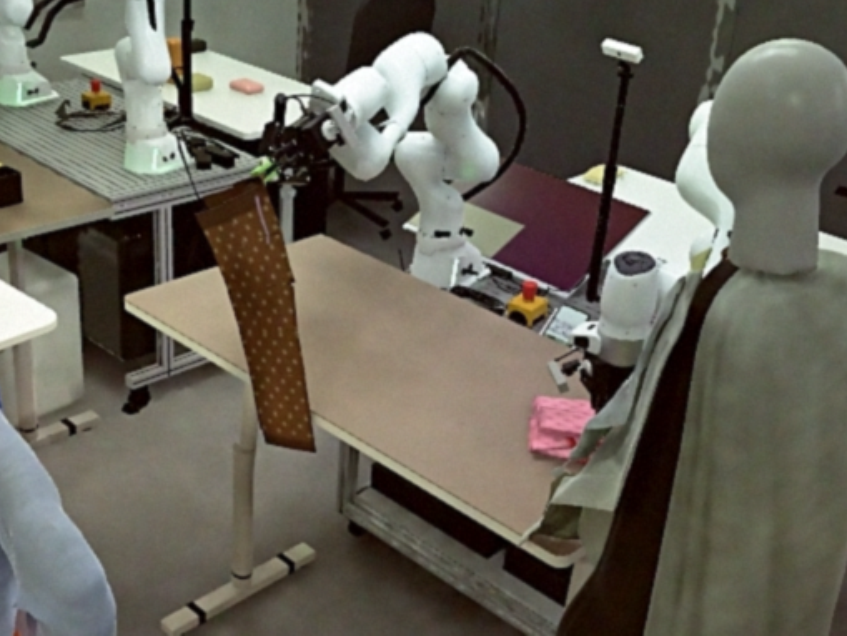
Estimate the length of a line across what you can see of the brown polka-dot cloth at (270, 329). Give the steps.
True size: about 52.0 cm
Opposite edges: (227, 188), (307, 451)
Apparent size = sqrt((307 - 227)^2 + (451 - 188)^2) = 275 px
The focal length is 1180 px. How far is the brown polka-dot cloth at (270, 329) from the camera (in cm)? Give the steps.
Depth = focal length * true size / apparent size = 1180 * 52.0 / 275 = 223.1 cm
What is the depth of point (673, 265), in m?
1.991
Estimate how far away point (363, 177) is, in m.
2.280
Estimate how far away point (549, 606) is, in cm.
288.3
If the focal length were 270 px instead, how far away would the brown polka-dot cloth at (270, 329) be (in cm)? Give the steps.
Depth = focal length * true size / apparent size = 270 * 52.0 / 275 = 51.1 cm
